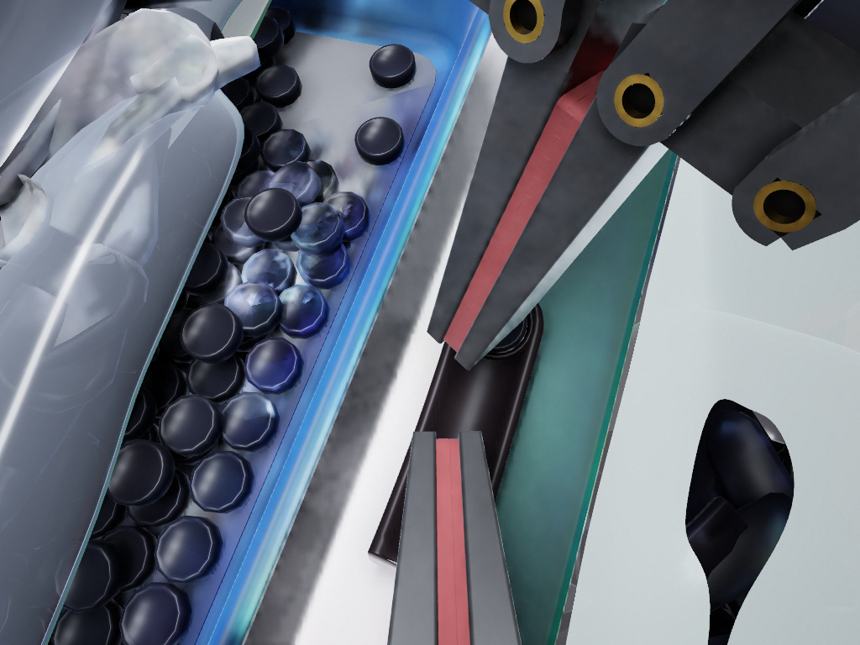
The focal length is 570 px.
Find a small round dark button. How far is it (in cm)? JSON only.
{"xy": [390, 141], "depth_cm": 18.9}
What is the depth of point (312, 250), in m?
0.17
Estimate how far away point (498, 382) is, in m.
0.16
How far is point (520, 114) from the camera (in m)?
0.08
